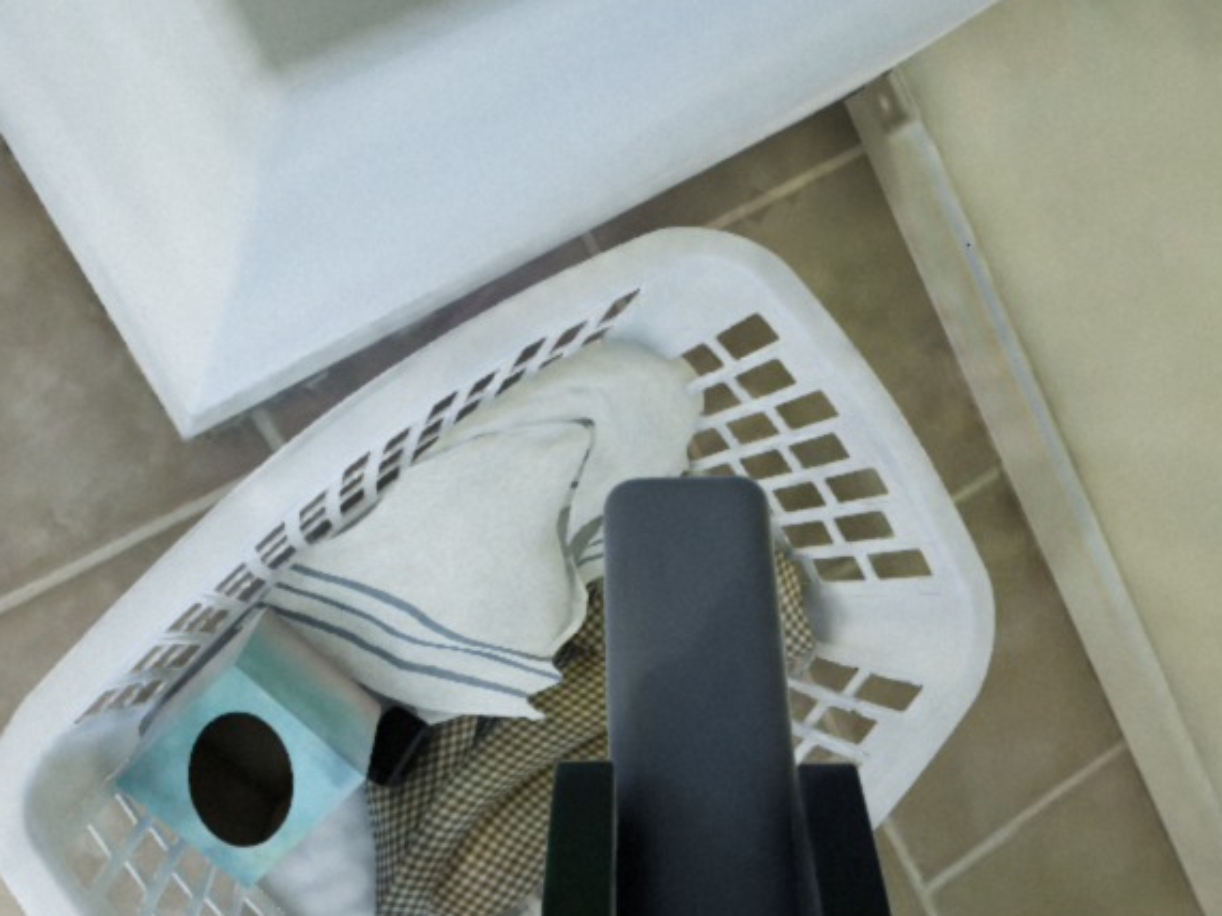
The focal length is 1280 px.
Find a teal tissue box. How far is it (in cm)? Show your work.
Position in the image: (287, 741)
Edges: (181, 836), (333, 665)
Span in the image = sqrt((333 - 181)**2 + (836 - 665)**2) = 229 px
Physical span ~ 16.0 cm
Depth = focal length * physical span / span in the image = 1280 * 16.0 / 229 = 89.4 cm
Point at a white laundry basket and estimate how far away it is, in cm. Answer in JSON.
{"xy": [698, 275], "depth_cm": 82.7}
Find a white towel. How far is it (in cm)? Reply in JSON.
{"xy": [401, 583], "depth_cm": 89.1}
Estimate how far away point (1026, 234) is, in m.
1.009
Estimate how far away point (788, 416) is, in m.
1.100
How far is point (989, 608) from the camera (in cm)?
88.4
